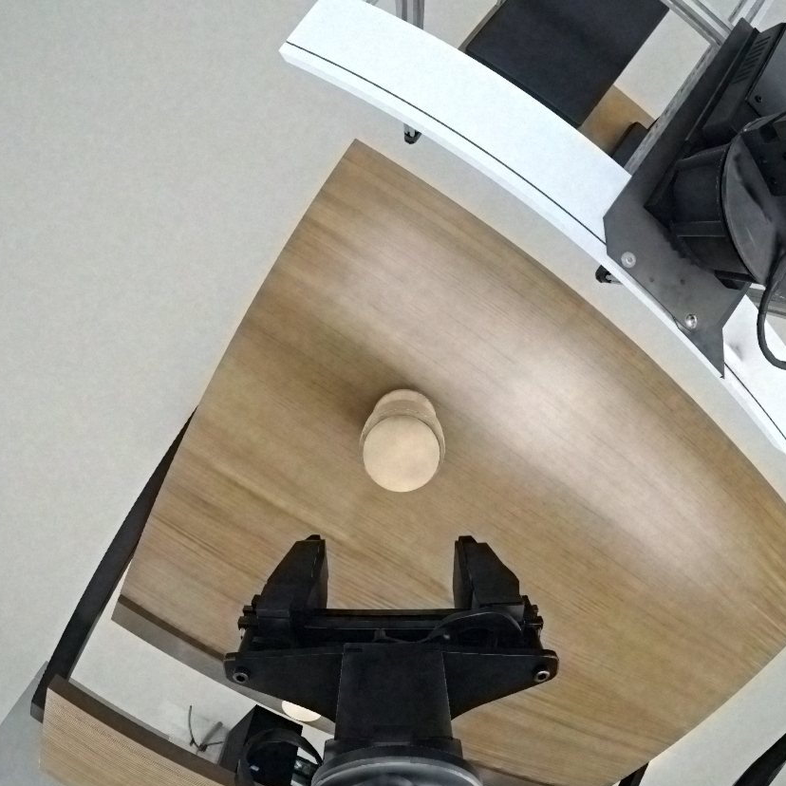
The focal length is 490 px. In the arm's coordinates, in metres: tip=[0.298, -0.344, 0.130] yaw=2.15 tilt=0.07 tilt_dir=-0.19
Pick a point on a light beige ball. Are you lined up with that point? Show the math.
Light beige ball: at (400, 453)
Spot straight below the gripper: (395, 489)
Gap right in the image ≈ 0.002 m
Gap up in the image ≈ 0.023 m
Image right, in the arm's axes = (cos(yaw), sin(yaw)) = (cos(2.15), sin(2.15)) = (-0.547, 0.837)
Image up, in the arm's axes = (-sin(yaw), cos(yaw)) = (-0.837, -0.547)
Move = gap right · image right + gap up · image up = 0.002 · (-0.547, 0.837) + 0.023 · (-0.837, -0.547) = (-0.020, -0.011) m
New position = tip + move = (0.298, -0.344) + (-0.020, -0.011) = (0.278, -0.355) m
Length of the move = √((-0.020)² + (-0.011)²) = 0.023 m
Lined up (within 0.02 m)? 0.023 ≥ 0.02, so no
